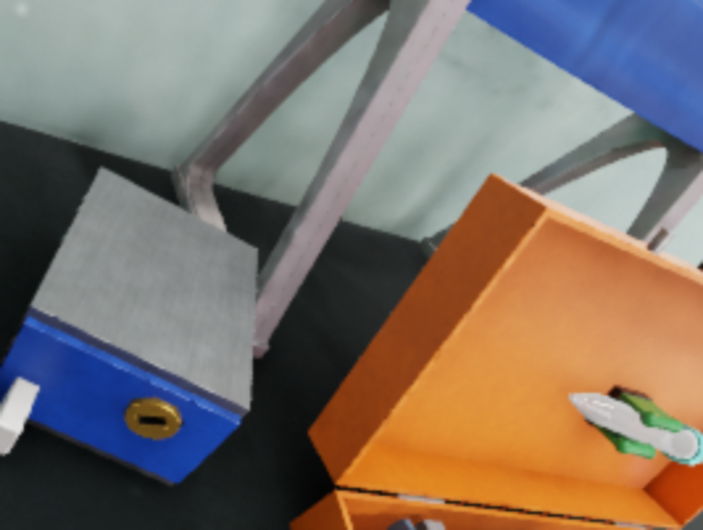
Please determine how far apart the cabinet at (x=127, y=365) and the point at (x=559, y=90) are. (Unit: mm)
479 mm
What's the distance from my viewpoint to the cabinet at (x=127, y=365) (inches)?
8.2 in
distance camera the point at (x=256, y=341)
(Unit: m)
0.342 m
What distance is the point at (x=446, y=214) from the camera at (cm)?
65.1 cm
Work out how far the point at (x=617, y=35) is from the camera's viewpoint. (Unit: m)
0.374 m
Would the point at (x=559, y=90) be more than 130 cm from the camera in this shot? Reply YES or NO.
NO
